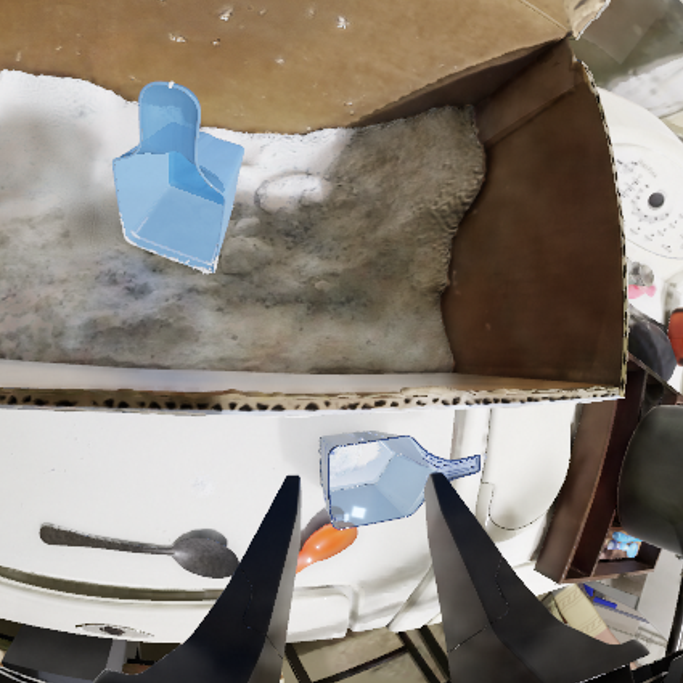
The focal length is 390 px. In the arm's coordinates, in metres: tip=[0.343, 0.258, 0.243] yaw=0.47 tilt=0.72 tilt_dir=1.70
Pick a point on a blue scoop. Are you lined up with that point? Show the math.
Blue scoop: at (368, 471)
Where the gripper would land, going straight down: (268, 407)
Gap right in the image ≈ 0.088 m
Gap up in the image ≈ -0.061 m
Image right, in the arm's axes = (cos(yaw), sin(yaw)) = (cos(0.47), sin(0.47)) = (0.892, 0.453)
Image up, in the arm's axes = (-sin(yaw), cos(yaw)) = (-0.453, 0.892)
Move = gap right * image right + gap up * image up = 0.088 * (0.892, 0.453) + (-0.061) * (-0.453, 0.892) = (0.106, -0.015) m
New position = tip + move = (0.343, 0.258) + (0.106, -0.015) = (0.449, 0.243) m
Distance to move = sqrt(0.106^2 + (-0.015)^2) = 0.107 m
Lined up (within 0.02 m)? 0.107 >= 0.02, so no
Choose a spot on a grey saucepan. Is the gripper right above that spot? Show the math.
Grey saucepan: at (666, 439)
Where the gripper would land, going straight down: (268, 407)
Gap right in the image ≈ 0.419 m
Gap up in the image ≈ -0.048 m
Image right, in the arm's axes = (cos(yaw), sin(yaw)) = (cos(0.47), sin(0.47)) = (0.892, 0.453)
Image up, in the arm's axes = (-sin(yaw), cos(yaw)) = (-0.453, 0.892)
Move = gap right * image right + gap up * image up = 0.419 * (0.892, 0.453) + (-0.048) * (-0.453, 0.892) = (0.395, 0.147) m
New position = tip + move = (0.343, 0.258) + (0.395, 0.147) = (0.738, 0.405) m
Distance to move = sqrt(0.395^2 + 0.147^2) = 0.421 m
Lined up (within 0.02 m)? 0.421 >= 0.02, so no
